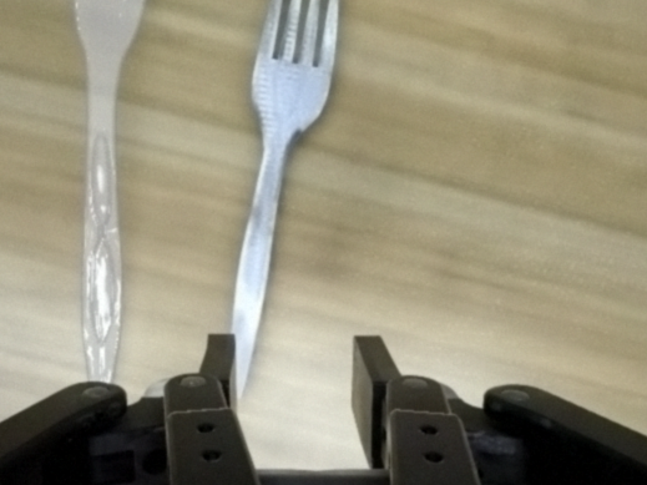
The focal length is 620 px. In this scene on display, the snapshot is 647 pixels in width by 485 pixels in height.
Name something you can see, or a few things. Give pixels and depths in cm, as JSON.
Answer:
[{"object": "clear plastic fork", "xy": [107, 36], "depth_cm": 20.5}]

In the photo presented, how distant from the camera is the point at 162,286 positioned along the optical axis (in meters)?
0.226

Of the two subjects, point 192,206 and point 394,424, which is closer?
point 394,424

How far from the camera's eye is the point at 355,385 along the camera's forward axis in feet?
0.547

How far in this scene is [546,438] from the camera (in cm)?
11.5

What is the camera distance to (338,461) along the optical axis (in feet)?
0.793

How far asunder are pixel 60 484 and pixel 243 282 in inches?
4.47

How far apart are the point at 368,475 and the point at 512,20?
0.179 m

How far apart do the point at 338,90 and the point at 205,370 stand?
12.2cm

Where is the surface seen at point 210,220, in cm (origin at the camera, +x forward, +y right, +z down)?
(22.4, -4.2, -0.8)

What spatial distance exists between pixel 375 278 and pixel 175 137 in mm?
90

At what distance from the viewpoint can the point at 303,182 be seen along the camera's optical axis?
22.5 cm

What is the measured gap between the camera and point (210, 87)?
0.218 metres

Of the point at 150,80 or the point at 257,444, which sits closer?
the point at 150,80

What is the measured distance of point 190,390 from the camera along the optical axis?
121 millimetres

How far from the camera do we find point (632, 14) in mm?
227

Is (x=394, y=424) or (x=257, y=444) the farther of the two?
(x=257, y=444)

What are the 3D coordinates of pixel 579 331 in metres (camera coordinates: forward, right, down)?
(0.242, 0.095, 0.033)
